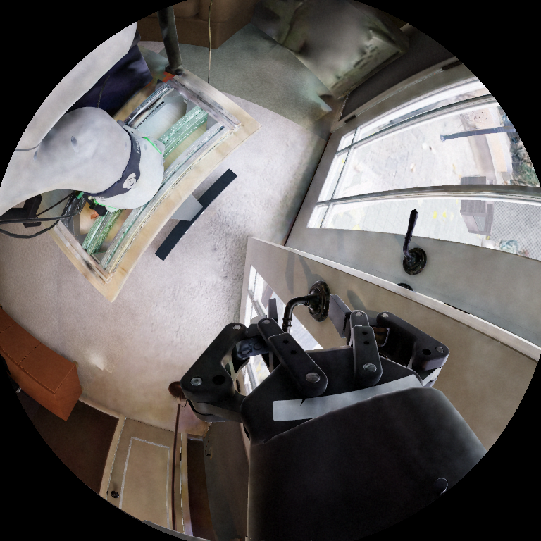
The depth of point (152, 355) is 114 centimetres.
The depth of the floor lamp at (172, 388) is 121 centimetres.
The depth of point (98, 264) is 34 centimetres.
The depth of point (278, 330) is 11 centimetres.
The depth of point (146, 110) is 28 centimetres.
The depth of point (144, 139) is 24 centimetres.
